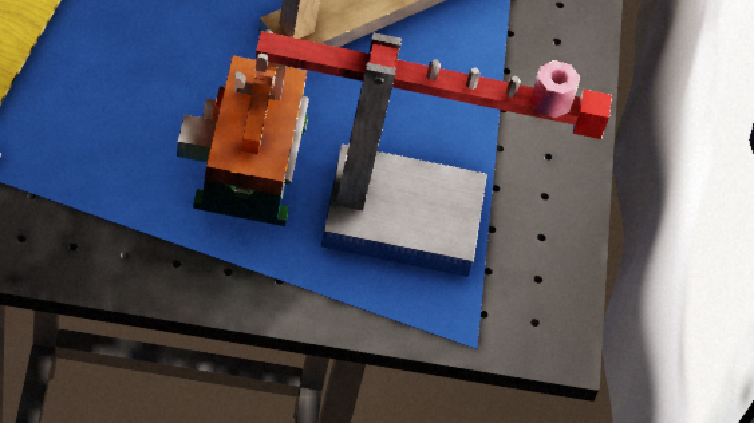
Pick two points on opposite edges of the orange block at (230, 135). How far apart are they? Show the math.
Physical size ≈ 6.8 cm
Opposite edges: (182, 125), (298, 149)
Size in the image = √((298 − 182)² + (149 − 125)²) = 118 px
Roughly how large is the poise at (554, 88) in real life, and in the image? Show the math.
Physical size ≈ 3.0 cm
Opposite edges: (546, 116), (563, 62)
Size in the image = √((563 − 546)² + (116 − 62)²) = 57 px
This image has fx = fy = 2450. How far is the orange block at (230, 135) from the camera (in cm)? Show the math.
Distance from the camera = focal length × physical size ÷ size in the image = 2450 × 6.8 ÷ 118 = 141.2 cm
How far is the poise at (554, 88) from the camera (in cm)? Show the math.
Distance from the camera = focal length × physical size ÷ size in the image = 2450 × 3.0 ÷ 57 = 128.9 cm
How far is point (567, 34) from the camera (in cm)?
154.2
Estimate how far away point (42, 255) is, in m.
1.402
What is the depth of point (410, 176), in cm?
143.9
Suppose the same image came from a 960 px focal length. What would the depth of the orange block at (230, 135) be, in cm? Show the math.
Distance from the camera = focal length × physical size ÷ size in the image = 960 × 6.8 ÷ 118 = 55.3 cm
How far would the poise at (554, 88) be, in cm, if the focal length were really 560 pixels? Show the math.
Distance from the camera = focal length × physical size ÷ size in the image = 560 × 3.0 ÷ 57 = 29.5 cm
